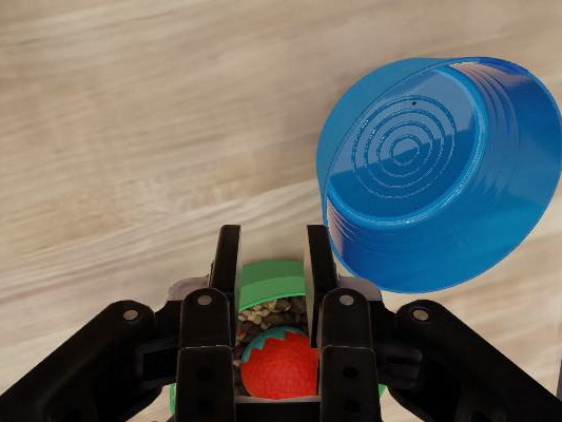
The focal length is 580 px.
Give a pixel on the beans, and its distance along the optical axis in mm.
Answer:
[287, 318], 317 mm

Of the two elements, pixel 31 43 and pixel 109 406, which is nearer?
pixel 109 406

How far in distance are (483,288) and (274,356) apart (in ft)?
0.506

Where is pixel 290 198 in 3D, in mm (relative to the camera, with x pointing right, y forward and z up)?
(5, 306, 6)

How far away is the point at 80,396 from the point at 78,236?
0.561ft

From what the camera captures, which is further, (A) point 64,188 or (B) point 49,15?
(A) point 64,188

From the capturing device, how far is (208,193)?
29.3 cm

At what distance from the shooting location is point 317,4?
10.27 inches

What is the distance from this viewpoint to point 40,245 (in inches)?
11.16

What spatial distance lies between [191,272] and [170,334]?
0.169m

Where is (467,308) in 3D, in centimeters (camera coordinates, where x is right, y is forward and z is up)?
(12.2, 38.0, -6.4)

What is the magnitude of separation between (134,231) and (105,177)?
33 millimetres

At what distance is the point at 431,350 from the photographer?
0.454 feet

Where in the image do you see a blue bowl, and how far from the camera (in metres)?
(439, 193), 0.324 metres

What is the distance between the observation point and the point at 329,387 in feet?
0.390

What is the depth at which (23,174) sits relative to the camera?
0.867 feet

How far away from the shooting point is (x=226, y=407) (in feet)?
0.372

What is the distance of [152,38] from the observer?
0.250 m

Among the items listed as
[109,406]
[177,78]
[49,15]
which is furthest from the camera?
[177,78]
